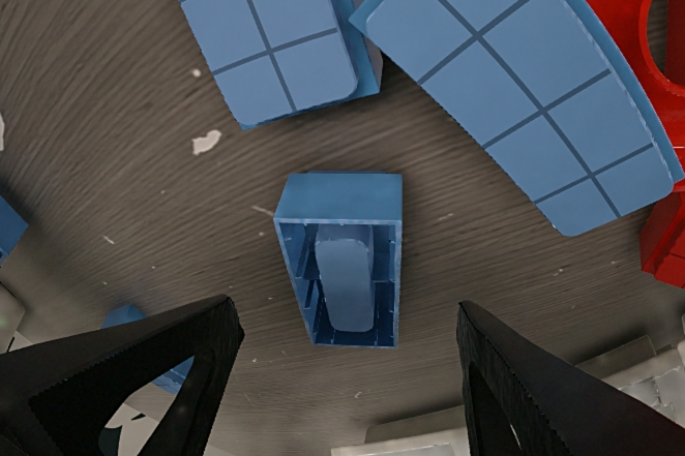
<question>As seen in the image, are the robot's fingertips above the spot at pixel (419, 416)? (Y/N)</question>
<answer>Y.</answer>
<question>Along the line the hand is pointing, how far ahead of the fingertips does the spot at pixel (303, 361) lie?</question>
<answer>Roughly 0.07 meters.</answer>
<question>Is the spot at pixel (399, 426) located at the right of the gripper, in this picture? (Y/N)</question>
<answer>Y.</answer>
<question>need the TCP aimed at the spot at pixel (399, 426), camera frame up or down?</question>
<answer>Down.</answer>
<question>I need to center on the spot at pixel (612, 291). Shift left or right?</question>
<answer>Right.</answer>
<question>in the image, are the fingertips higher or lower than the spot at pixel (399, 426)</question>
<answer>Higher.</answer>
